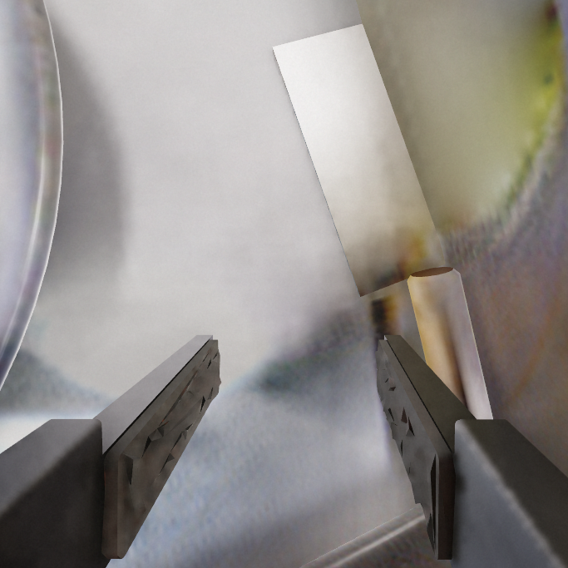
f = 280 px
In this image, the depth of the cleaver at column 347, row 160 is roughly 5.7 in.
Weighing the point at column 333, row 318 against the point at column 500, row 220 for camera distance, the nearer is the point at column 500, row 220.
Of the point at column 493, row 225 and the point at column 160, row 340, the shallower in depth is the point at column 493, row 225.
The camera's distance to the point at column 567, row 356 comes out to 4.1 in.
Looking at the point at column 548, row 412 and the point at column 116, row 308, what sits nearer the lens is the point at column 548, row 412.
